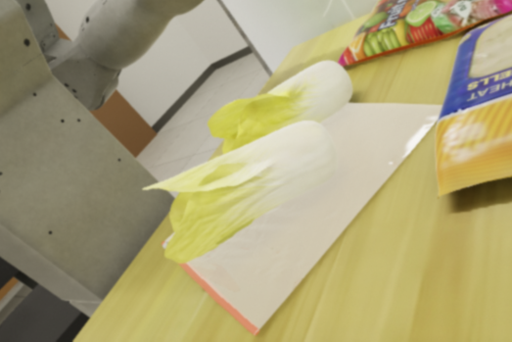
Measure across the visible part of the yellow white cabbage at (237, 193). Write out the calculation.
True size: about 18.6 cm
Edge pixels: (171, 222), (336, 151)
Apparent size = sqrt((336 - 171)^2 + (222 - 151)^2) = 180 px
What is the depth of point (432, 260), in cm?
29.6
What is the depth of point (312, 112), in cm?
50.8
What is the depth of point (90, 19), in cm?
65.0
